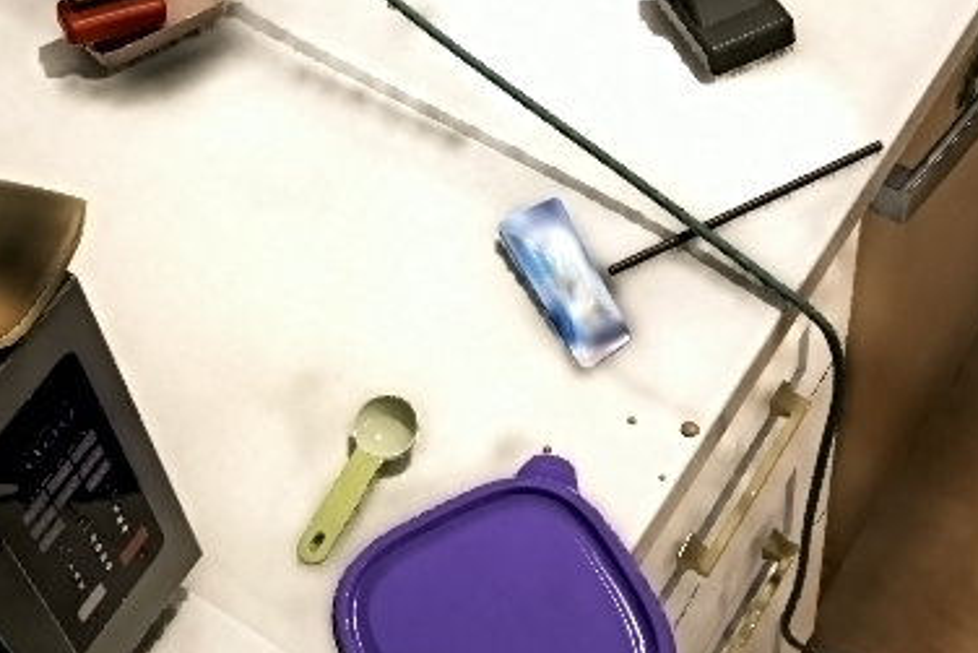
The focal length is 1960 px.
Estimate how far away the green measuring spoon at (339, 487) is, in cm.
119.6
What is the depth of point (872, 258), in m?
1.48
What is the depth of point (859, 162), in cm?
126.7
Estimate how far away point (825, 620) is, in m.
2.03
